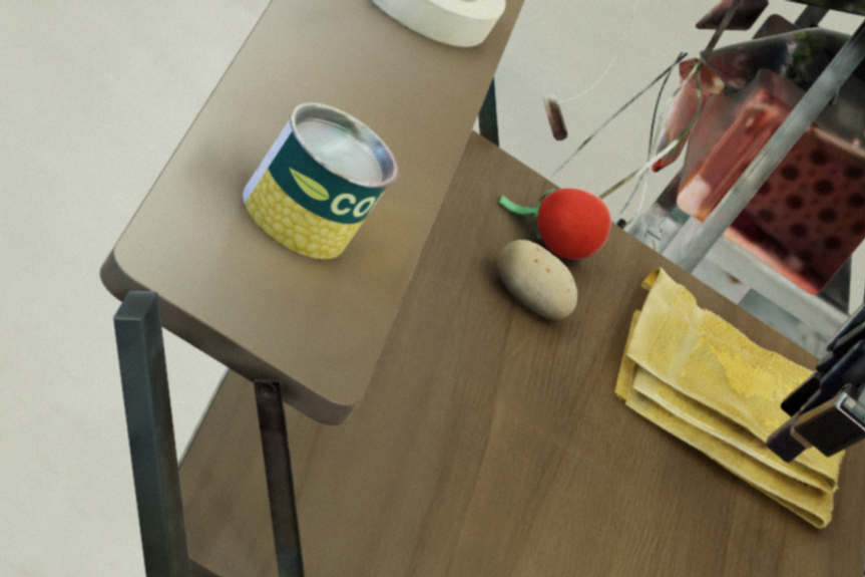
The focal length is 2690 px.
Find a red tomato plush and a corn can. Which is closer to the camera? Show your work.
Red tomato plush: pixel (578, 220), depth ≈ 187.7 cm
Corn can: pixel (351, 173), depth ≈ 144.0 cm
Depths: 144.0 < 187.7
Closer: corn can
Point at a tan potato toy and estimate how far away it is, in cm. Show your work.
Pixel: (525, 269)
Endpoints: (506, 246), (571, 311)
Size in the image = √((571 - 506)² + (311 - 246)²) = 92 px
Physical size ≈ 6.2 cm
Depth = focal length · physical size / size in the image = 2690 · 6.2 / 92 = 181.3 cm
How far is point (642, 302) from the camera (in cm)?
193.3
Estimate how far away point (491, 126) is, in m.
1.974
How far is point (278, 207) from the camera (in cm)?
143.3
